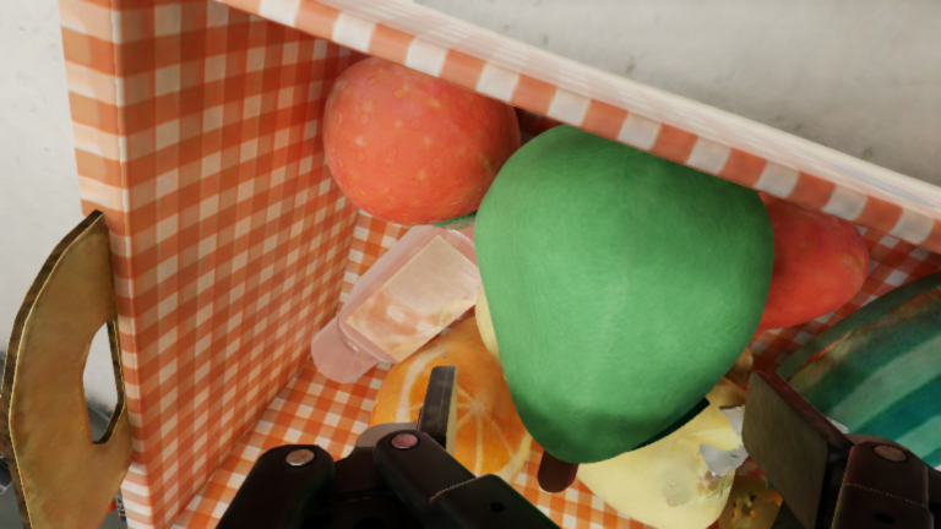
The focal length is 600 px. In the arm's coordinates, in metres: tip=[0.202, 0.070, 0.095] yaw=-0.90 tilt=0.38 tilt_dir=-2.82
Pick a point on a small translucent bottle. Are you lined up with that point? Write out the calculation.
Small translucent bottle: pixel (430, 273)
Going straight down, the gripper lands at: (592, 369)
Error right in the image ≈ -0.052 m
Error up in the image ≈ 0.013 m
Image right, in the arm's axes = (cos(yaw), sin(yaw)) = (cos(-0.90), sin(-0.90)) = (0.622, -0.783)
Image up, in the arm's axes = (-sin(yaw), cos(yaw)) = (0.783, 0.622)
Move = error right × image right + error up × image up = -0.052 × (0.622, -0.783) + 0.013 × (0.783, 0.622) = (-0.022, 0.049) m
Goal = tip + move = (0.202, 0.070) + (-0.022, 0.049) = (0.180, 0.119) m
Length of the move = √((-0.022)² + 0.049²) = 0.054 m
Lined up (within 0.02 m)? 0.054 ≥ 0.02, so no
